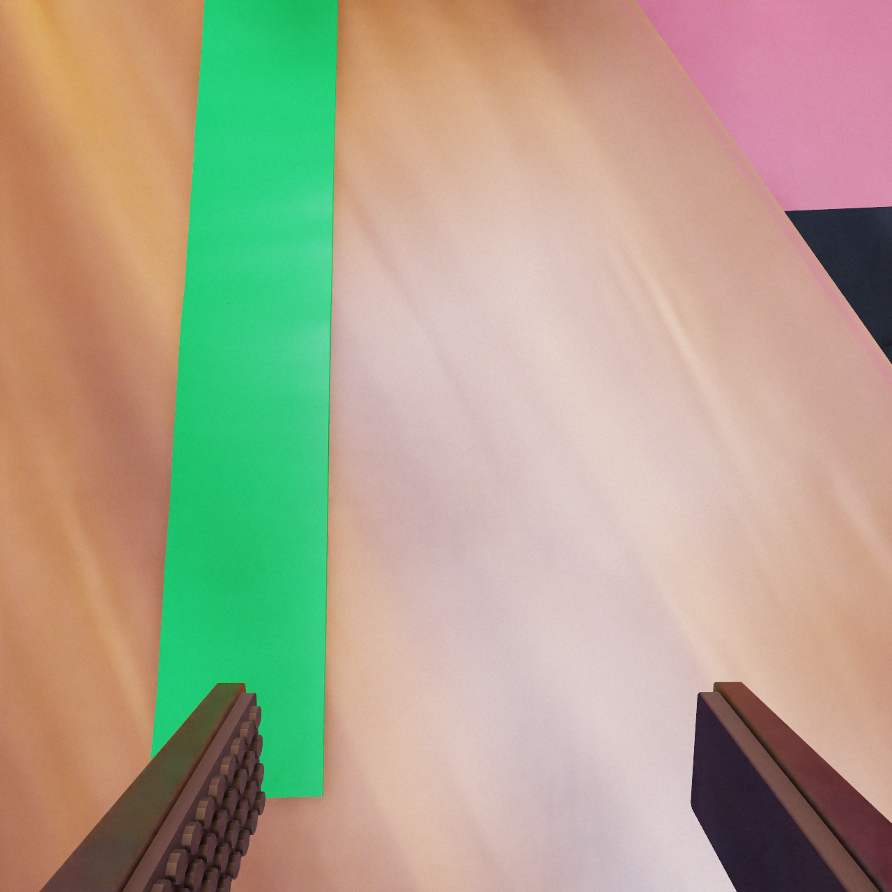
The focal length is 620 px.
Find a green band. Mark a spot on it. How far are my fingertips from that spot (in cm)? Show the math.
Where the fingertips would meet: at (476, 717), depth ≈ 10.7 cm
Green band: at (263, 527), depth ≈ 19.5 cm
Forward = object depth − fingertip depth = 19.5 − 10.7 = 8.8 cm
Right of the fingertips ≈ -6.2 cm
Down from the fingertips ≈ -2.1 cm
Distance = √(forward² + right² + down²) = √(8.8² + (-6.2)² + (-2.1)²) = 11.0 cm
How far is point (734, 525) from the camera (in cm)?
19.7
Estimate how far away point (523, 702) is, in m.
0.187
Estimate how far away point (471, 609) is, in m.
0.192
